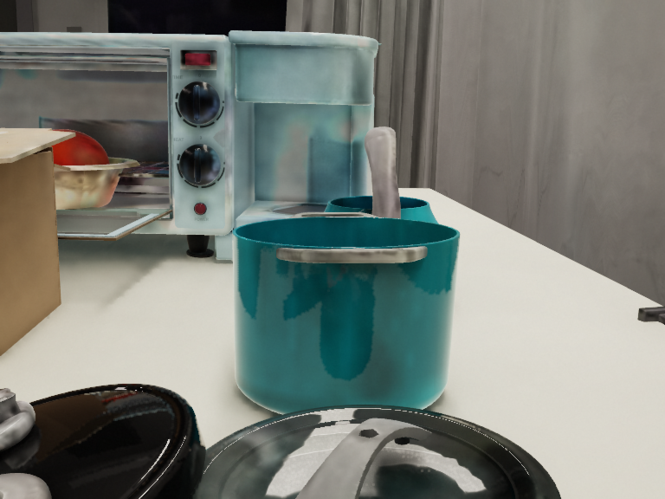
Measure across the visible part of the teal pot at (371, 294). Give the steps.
Real size ≈ 10.5 cm
Edge pixels: (233, 314), (454, 310)
Size in pixels = sqrt((454 - 233)^2 + (314 - 310)^2) = 221 px
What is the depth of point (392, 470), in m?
0.229
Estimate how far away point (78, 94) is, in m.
0.805
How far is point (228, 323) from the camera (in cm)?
47.9
